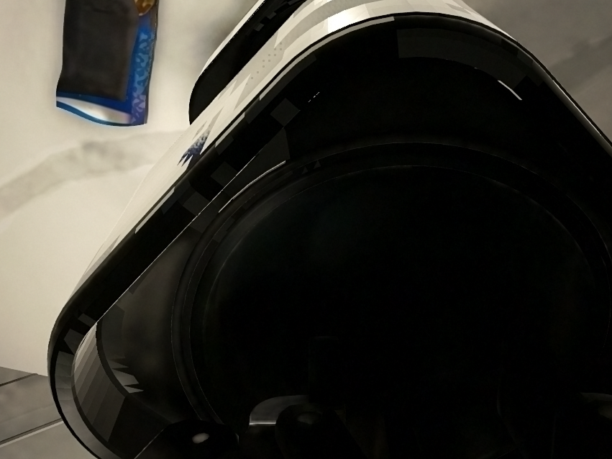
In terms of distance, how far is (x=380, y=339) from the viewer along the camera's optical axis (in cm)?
23.2

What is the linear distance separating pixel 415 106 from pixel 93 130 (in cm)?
29.1

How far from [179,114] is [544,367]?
0.29m

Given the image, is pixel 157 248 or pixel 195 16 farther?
pixel 195 16

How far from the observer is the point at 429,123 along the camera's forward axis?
0.481ft

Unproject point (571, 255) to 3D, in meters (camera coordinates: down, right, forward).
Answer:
(0.007, 0.071, 0.176)

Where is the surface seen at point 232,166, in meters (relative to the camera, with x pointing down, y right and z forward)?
(-0.012, -0.014, 0.131)

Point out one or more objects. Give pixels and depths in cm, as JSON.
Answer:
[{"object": "blue wrapped snack bar", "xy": [94, 93], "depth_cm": 37.2}, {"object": "black container", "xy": [484, 264], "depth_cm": 21.7}]

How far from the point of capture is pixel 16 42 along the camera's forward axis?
0.37m

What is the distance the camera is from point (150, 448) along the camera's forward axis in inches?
4.33

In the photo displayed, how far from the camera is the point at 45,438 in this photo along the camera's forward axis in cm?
43.5

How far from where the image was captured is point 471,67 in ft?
0.46

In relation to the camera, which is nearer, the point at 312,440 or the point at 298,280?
the point at 312,440

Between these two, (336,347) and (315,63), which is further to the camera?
(336,347)

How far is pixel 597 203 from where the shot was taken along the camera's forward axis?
0.16 m

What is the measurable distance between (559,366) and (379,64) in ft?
0.35

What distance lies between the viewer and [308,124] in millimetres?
147
